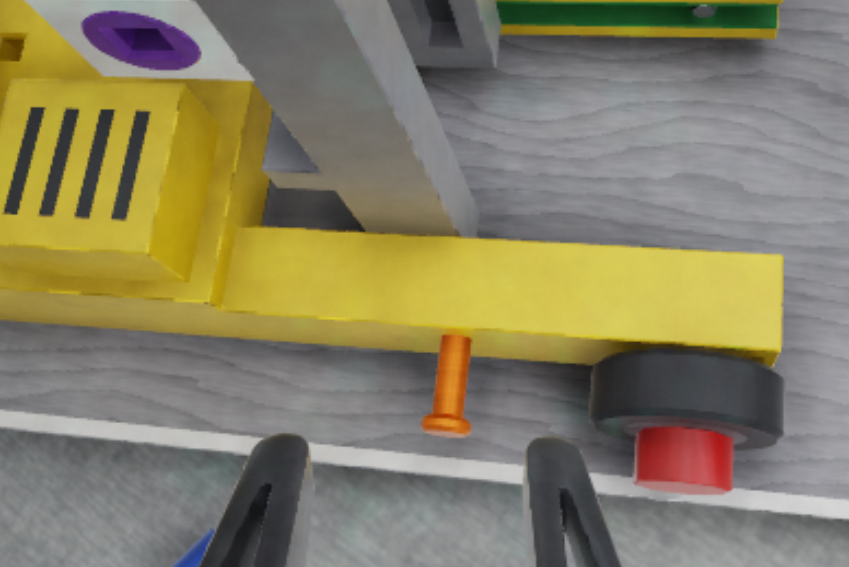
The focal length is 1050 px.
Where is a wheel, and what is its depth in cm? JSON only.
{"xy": [692, 410], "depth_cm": 15.0}
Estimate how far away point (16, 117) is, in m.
0.17
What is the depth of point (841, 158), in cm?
19.1
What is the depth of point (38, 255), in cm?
16.2
